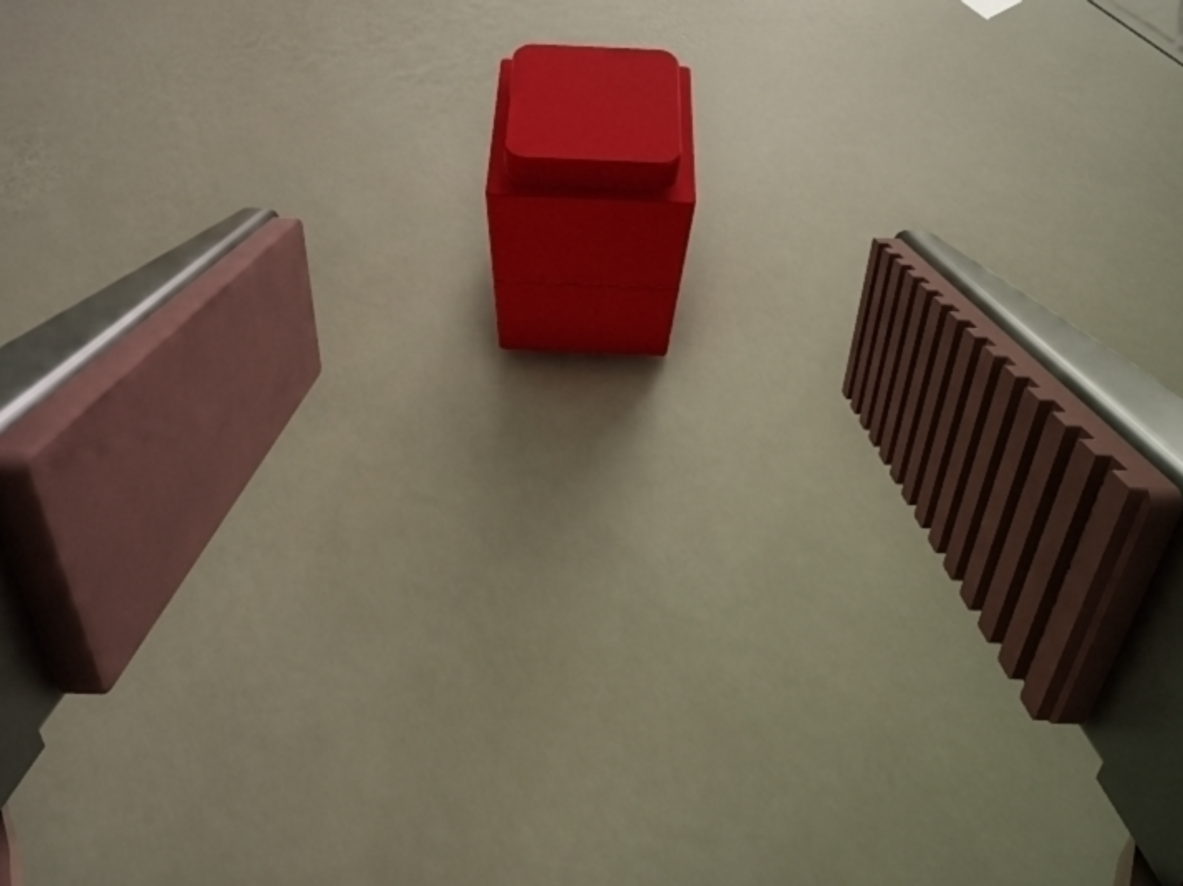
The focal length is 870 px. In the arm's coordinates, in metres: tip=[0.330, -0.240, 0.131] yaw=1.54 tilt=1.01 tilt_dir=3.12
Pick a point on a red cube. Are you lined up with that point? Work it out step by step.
Red cube: pixel (582, 125)
Where the gripper would land if lowered straight down: (578, 470)
Error right in the image ~ -0.001 m
Error up in the image ~ 0.035 m
Image right, in the arm's axes = (cos(yaw), sin(yaw)) = (cos(1.54), sin(1.54)) = (0.031, 1.000)
Image up, in the arm's axes = (-sin(yaw), cos(yaw)) = (-1.000, 0.031)
Move = error right * image right + error up * image up = -0.001 * (0.031, 1.000) + 0.035 * (-1.000, 0.031) = (-0.035, 0.000) m
Goal = tip + move = (0.330, -0.240) + (-0.035, 0.000) = (0.295, -0.240) m
Length of the move = sqrt((-0.035)**2 + 0.000**2) = 0.035 m
Lined up (within 0.02 m)? 0.035 >= 0.02, so no
